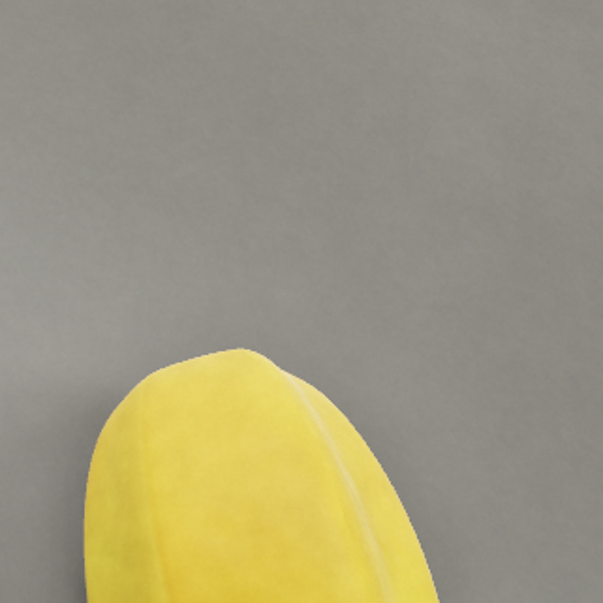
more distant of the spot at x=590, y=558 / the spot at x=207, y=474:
spot at x=590, y=558
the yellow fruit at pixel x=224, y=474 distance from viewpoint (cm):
15.2
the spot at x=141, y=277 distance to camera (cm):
22.3
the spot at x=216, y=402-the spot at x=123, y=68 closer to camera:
spot at x=216, y=402
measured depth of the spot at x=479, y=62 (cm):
28.0
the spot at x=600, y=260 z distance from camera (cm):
25.5
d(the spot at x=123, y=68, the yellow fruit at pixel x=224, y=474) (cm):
13.1
